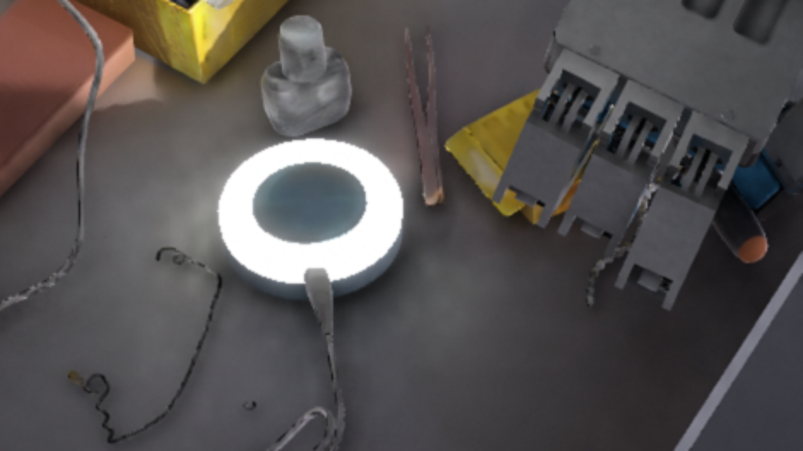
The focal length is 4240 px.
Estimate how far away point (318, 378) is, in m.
1.897
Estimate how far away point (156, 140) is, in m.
2.002
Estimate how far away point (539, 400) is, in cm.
187.7
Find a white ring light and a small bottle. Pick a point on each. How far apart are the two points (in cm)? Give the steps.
White ring light: pixel (342, 205), depth: about 192.8 cm
Small bottle: pixel (277, 89), depth: about 196.9 cm
Gap across the image: about 6.1 cm
Depth gap = 196.9 - 192.8 = 4.1 cm
Distance = sqrt(gap across the image^2 + depth gap^2) = sqrt(6.1^2 + 4.1^2) = 7.3 cm
